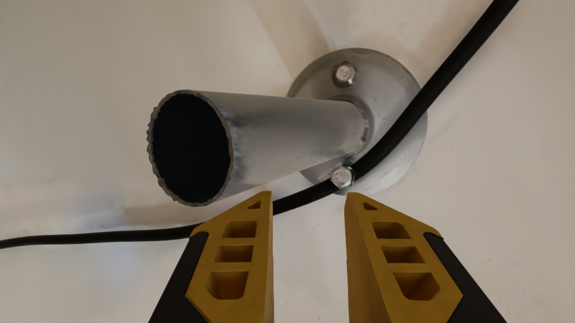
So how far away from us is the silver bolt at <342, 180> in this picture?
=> 14 centimeters
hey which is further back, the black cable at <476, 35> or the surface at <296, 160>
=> The black cable at <476, 35>
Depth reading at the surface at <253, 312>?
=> 7 centimeters
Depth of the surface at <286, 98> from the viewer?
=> 9 centimeters
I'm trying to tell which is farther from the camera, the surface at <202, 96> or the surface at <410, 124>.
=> The surface at <410, 124>
